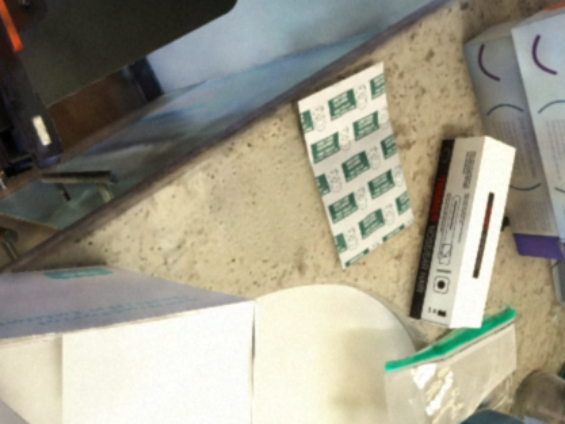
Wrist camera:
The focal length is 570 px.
the toothpaste box at pixel 556,58 camera distance ... 0.47m
depth reading for point 527,67 ... 0.48m
the tablet strip at pixel 366,140 depth (from camera) ... 0.45m
distance camera to the clear zip bag at pixel 428,409 ... 0.53m
the clear zip bag at pixel 428,409 → the toothpaste box at pixel 556,58 length ... 0.31m
point 335,197 distance from viewpoint ... 0.44m
point 365,290 depth estimate ... 0.47m
estimated depth of point 183,61 ... 1.06m
